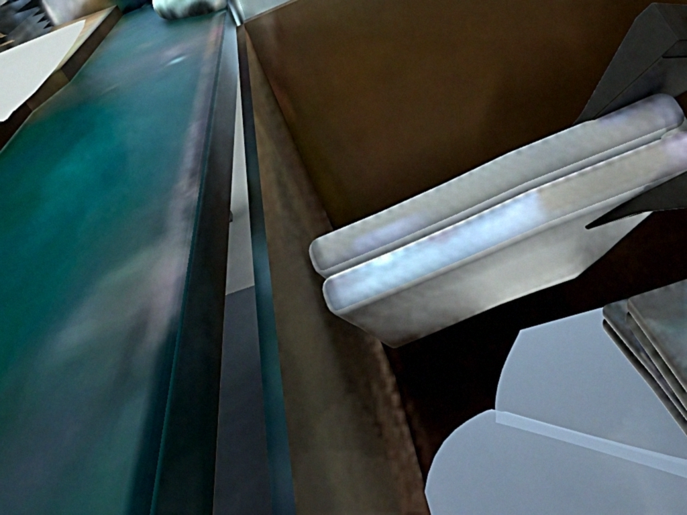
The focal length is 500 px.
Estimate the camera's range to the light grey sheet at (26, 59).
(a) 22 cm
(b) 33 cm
b
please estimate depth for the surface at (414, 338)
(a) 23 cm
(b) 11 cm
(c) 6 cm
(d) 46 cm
d
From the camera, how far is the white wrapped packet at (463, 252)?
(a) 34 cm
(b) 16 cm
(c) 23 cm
c
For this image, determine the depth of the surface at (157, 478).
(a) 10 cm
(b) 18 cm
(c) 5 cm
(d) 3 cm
a
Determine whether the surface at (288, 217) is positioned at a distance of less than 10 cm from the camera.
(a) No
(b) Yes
a
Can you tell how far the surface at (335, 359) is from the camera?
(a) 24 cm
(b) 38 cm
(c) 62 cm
a
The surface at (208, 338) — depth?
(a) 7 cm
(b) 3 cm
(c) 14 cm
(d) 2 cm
c
